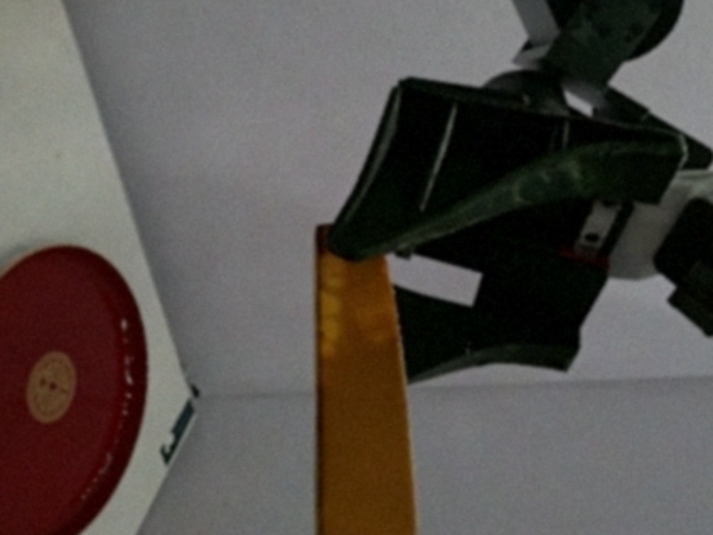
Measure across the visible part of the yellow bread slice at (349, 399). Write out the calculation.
Physical span ≈ 2.3 cm
Edge pixels: (315, 399), (407, 399)
Apparent span = 407 - 315 = 92 px
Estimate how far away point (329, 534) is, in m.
0.113
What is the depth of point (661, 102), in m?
0.615
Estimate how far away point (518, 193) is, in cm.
17.0
